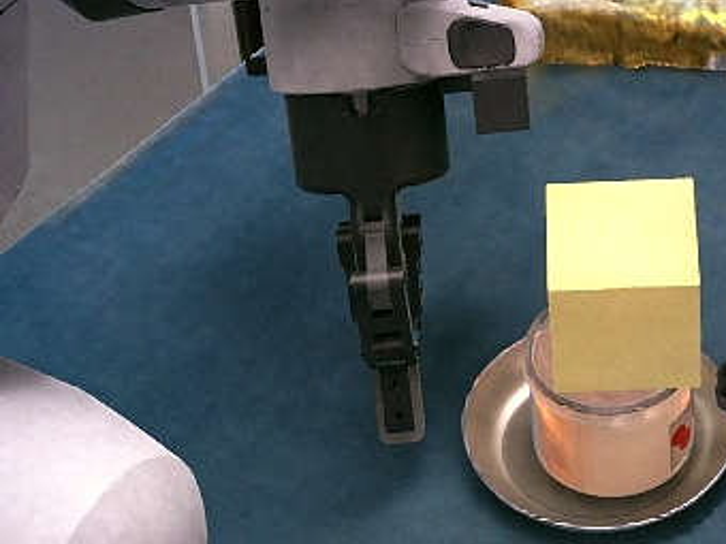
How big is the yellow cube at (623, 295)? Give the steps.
Real size ≈ 9.8 cm
Endpoints: (619, 181), (627, 390)
Apparent size = √((627 - 619)² + (390 - 181)²) = 209 px
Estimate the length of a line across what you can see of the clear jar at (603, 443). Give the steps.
Real size ≈ 7.8 cm
Endpoints: (533, 444), (693, 442)
Apparent size = √((693 - 533)² + (444 - 442)²) = 160 px
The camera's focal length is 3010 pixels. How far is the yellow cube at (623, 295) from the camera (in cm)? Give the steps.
Distance from the camera = focal length × real size / apparent size = 3010 × 9.8 / 209 = 141.1 cm
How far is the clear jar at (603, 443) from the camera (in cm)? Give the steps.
Distance from the camera = focal length × real size / apparent size = 3010 × 7.8 / 160 = 146.7 cm
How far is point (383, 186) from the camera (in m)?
1.40
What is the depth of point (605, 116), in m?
1.65
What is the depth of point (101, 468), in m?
0.98
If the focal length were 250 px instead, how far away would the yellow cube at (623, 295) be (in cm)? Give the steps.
Distance from the camera = focal length × real size / apparent size = 250 × 9.8 / 209 = 11.7 cm
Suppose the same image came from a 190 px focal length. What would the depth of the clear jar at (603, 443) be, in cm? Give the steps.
Distance from the camera = focal length × real size / apparent size = 190 × 7.8 / 160 = 9.3 cm
